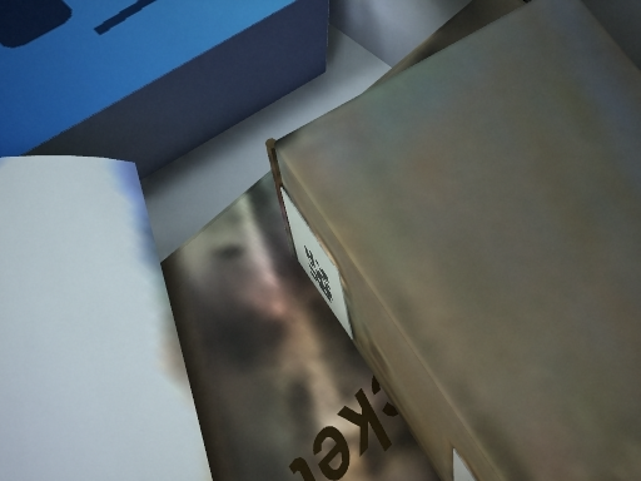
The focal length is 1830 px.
* **further back: pixel 462,465 or pixel 301,80:** Pixel 301,80
* **spatial distance pixel 145,153 to pixel 299,203:** 15 cm
* **proximity winner pixel 299,203 vs pixel 145,153:** Pixel 299,203
* **front-most of pixel 215,366, pixel 278,54:** Pixel 215,366
* **depth reading for pixel 97,60:** 56 cm
* **3D distance between pixel 97,60 and pixel 278,54:** 6 cm
